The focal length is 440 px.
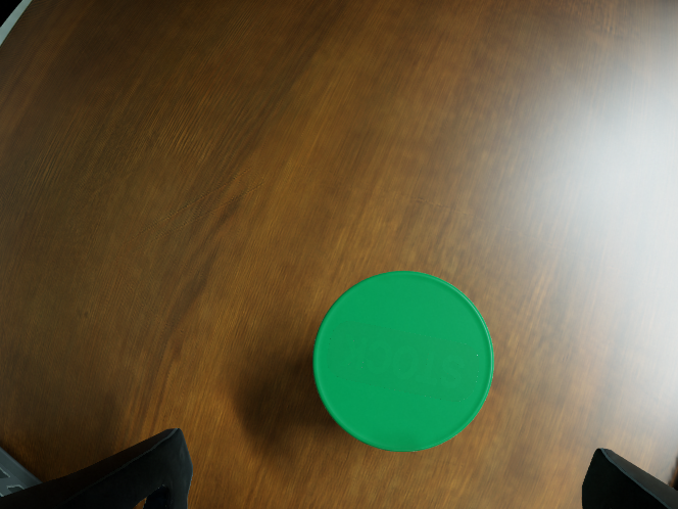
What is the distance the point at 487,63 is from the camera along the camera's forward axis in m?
0.267

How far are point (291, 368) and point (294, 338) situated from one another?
1.7 cm

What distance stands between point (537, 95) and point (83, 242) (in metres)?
0.327

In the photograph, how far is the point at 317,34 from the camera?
294mm

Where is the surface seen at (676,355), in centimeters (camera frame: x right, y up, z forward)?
(20.0, -5.6, 20.2)

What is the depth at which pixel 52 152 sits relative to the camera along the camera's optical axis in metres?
0.313

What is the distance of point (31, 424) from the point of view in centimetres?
26.1

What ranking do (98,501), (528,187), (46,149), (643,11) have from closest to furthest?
(98,501)
(528,187)
(643,11)
(46,149)

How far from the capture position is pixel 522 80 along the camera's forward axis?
0.260m

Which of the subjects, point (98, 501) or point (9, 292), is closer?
point (98, 501)

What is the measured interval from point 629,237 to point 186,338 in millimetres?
276

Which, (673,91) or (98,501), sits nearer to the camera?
(98,501)

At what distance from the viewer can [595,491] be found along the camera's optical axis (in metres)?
0.079

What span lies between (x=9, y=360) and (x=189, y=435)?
0.179 meters

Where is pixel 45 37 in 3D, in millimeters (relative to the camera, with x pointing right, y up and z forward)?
(-318, 236, 363)

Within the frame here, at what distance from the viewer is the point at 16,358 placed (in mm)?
275

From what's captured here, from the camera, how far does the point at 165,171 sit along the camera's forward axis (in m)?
0.285

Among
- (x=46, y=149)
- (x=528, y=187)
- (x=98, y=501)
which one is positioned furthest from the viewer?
(x=46, y=149)

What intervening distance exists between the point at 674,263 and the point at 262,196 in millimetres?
259

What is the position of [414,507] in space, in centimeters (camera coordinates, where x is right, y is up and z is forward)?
(3.8, -13.7, 20.9)

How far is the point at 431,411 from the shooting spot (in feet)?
0.473

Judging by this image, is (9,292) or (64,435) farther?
(9,292)

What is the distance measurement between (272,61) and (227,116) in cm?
5.0
